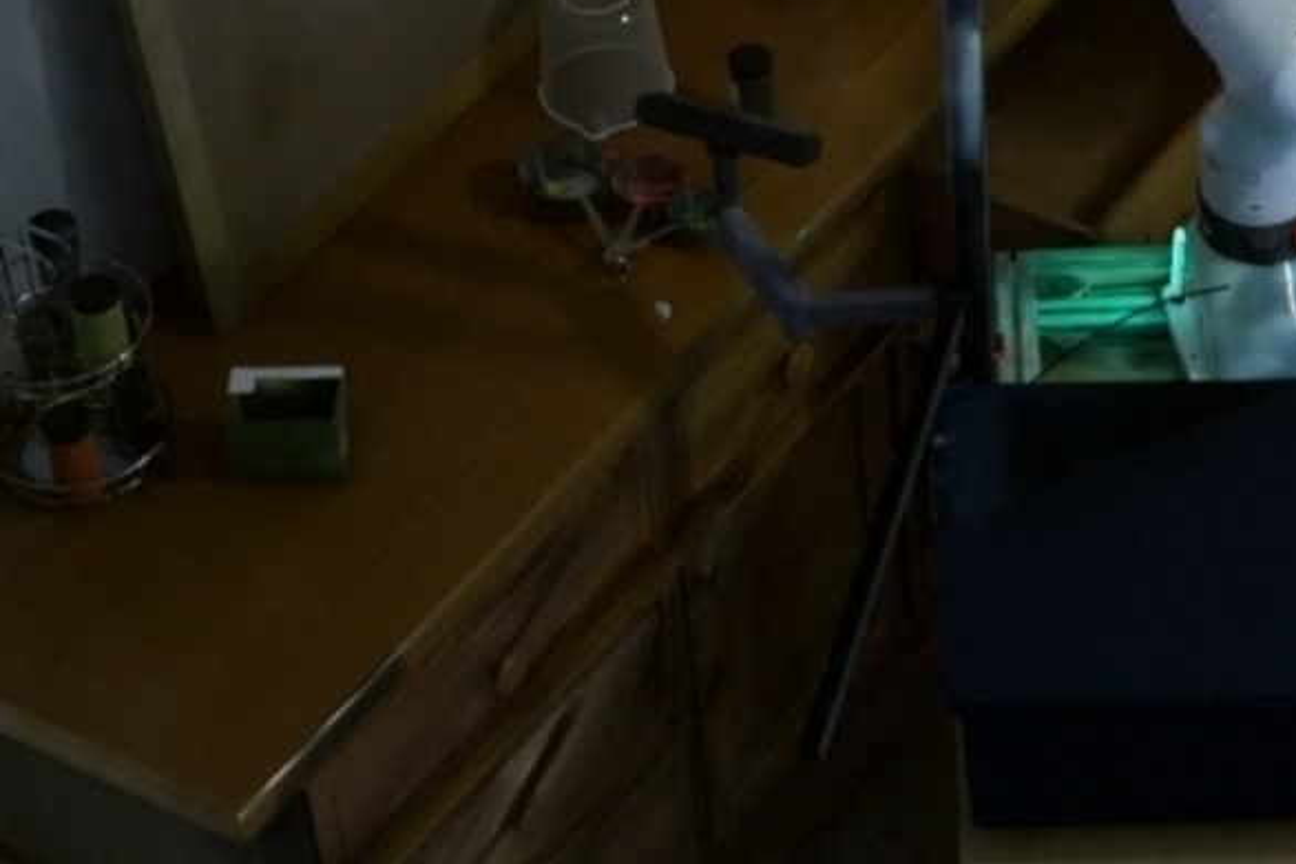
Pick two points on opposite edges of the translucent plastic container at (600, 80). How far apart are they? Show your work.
Actual size ≈ 11.7 cm
Edge pixels: (542, 53), (659, 24)
Size in pixels = √((659 − 542)² + (53 − 24)²) = 121 px
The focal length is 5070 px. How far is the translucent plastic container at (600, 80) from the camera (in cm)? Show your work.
Distance from the camera = focal length × actual size ÷ size in pixels = 5070 × 11.7 ÷ 121 = 490.2 cm
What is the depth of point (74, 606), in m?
4.494
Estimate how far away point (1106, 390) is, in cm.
454.4
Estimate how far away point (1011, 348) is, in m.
4.801
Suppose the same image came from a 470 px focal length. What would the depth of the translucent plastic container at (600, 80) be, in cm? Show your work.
Distance from the camera = focal length × actual size ÷ size in pixels = 470 × 11.7 ÷ 121 = 45.4 cm
